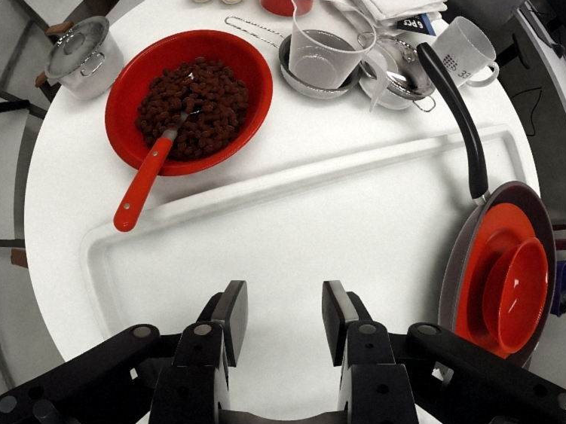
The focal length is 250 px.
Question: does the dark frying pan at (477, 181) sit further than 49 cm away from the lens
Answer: No.

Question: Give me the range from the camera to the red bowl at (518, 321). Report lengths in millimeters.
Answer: Looks like 230 mm.

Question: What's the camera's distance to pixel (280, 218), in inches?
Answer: About 9.4 in.

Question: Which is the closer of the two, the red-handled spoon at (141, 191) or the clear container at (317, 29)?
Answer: The red-handled spoon, by the look of it.

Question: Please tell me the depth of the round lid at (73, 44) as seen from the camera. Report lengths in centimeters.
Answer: The camera is 16.6 cm from the round lid at (73, 44).

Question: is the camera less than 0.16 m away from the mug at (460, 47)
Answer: No.

